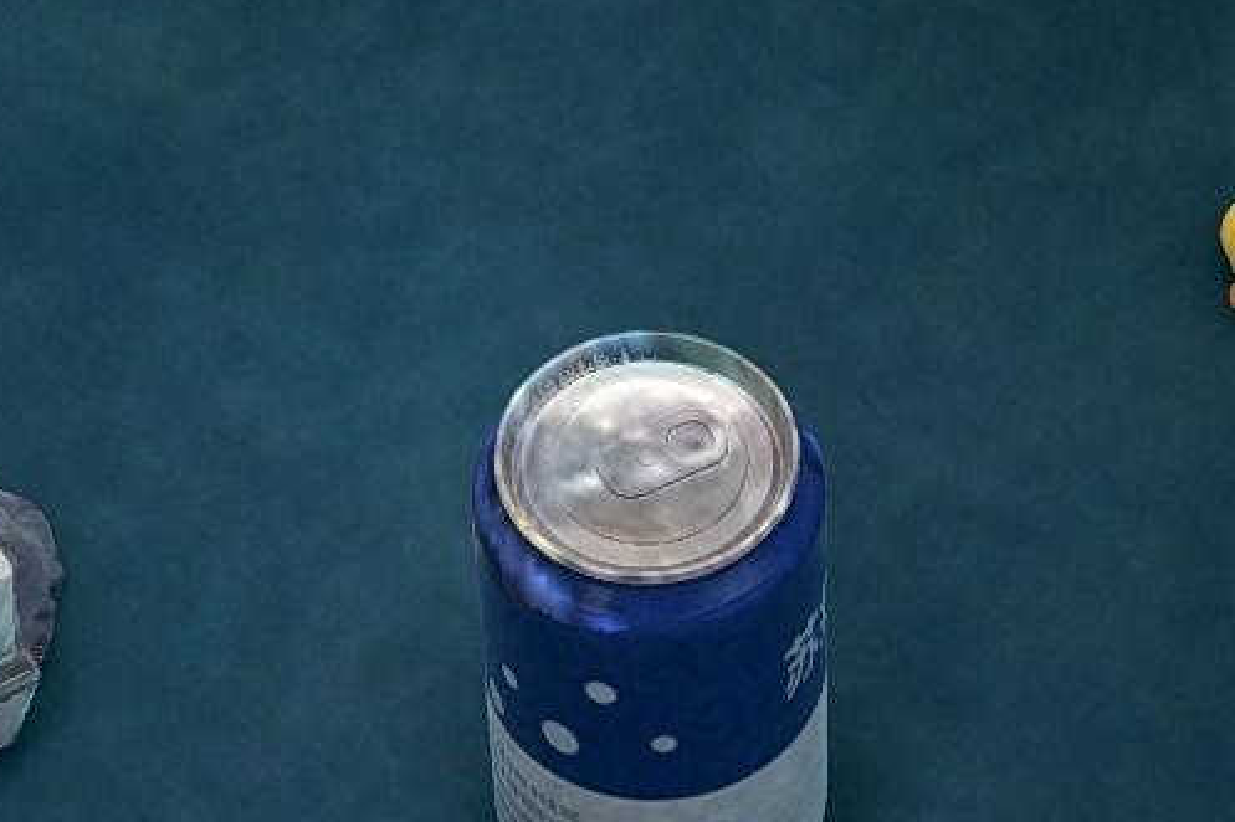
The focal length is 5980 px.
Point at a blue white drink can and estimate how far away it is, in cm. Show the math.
Location: (687, 684)
Edges: (477, 576), (826, 576)
Size in the image = 826 - 477 = 349 px
Real size ≈ 6.2 cm
Depth = focal length × real size / size in the image = 5980 × 6.2 / 349 = 106.2 cm
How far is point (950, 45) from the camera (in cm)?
126.8
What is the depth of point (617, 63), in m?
1.270
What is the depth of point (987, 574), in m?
1.184
